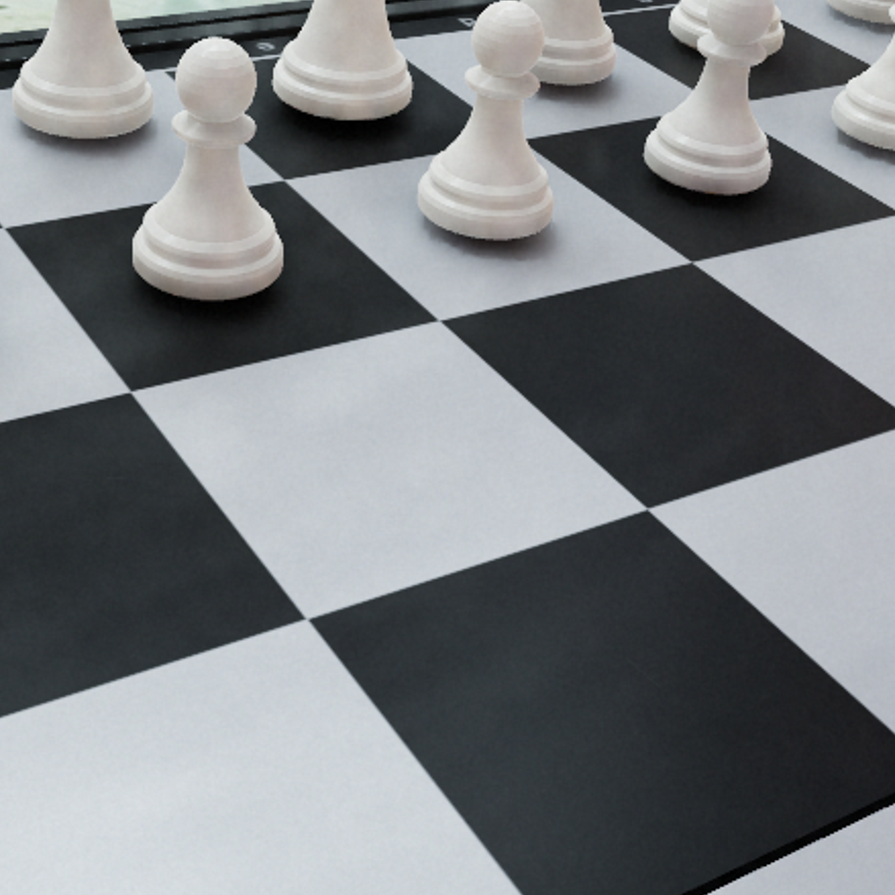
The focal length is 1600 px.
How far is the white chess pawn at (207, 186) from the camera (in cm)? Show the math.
Physical size: about 2.7 cm
Edge pixels: (207, 39), (207, 299)
Apparent size = 299 - 39 = 260 px
Distance = focal length * physical size / apparent size = 1600 * 2.7 / 260 = 16.6 cm
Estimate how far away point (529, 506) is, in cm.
14.4
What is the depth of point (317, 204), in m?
0.19
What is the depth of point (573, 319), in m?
0.17
